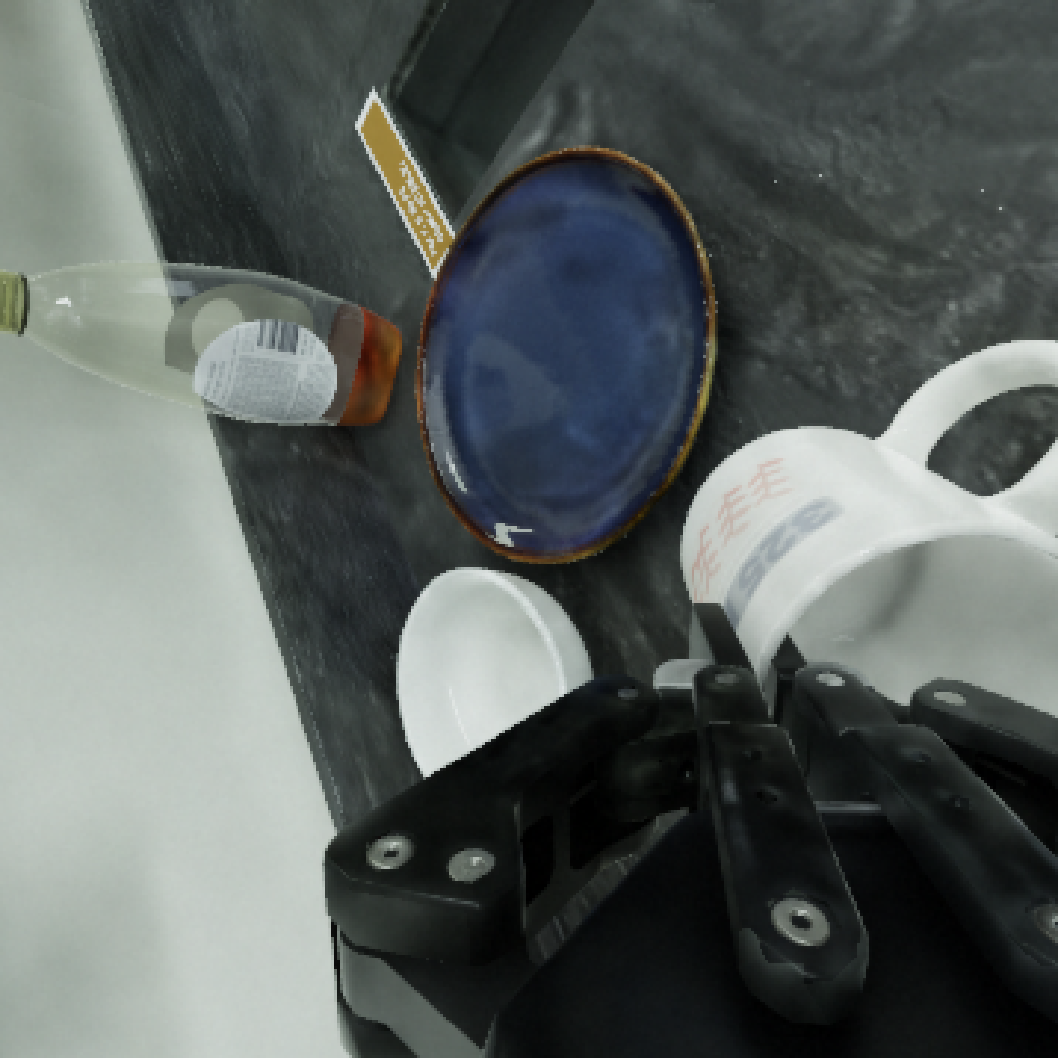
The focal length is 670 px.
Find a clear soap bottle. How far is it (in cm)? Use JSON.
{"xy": [234, 329], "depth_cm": 39.9}
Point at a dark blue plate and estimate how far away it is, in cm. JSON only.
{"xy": [536, 285], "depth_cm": 39.1}
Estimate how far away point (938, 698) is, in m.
0.113
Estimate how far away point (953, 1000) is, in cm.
6.3
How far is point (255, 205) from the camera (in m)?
0.626
